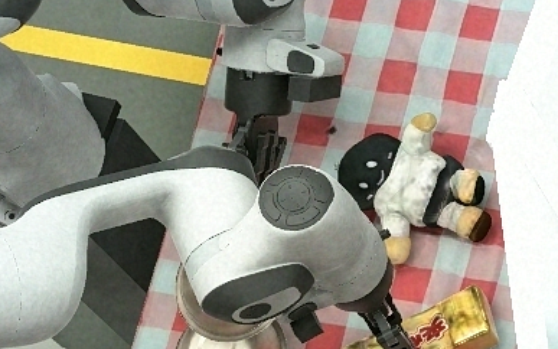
Q: Work out whether the spot at <121, 126> or the spot at <237, 303> is the more distant one.
A: The spot at <121, 126>.
Q: what is distance between the spot at <29, 16> and the gold snack package @ <466, 319>
A: 2.1 ft.
Q: Say the depth of the spot at <544, 219>.
A: 7.2 ft.
Q: Quick one: depth of the spot at <29, 16>?
A: 9.2 ft.
Q: The spot at <33, 2>: more than 17 ft from the lens or not?
A: No.
Q: How far off is the spot at <108, 204> from whoever took this picture?
A: 9.2 ft.
Q: depth from camera for the gold snack package @ <466, 319>
A: 10.3 ft.
Q: What is the depth value of the spot at <404, 212>?
A: 10.5 ft.
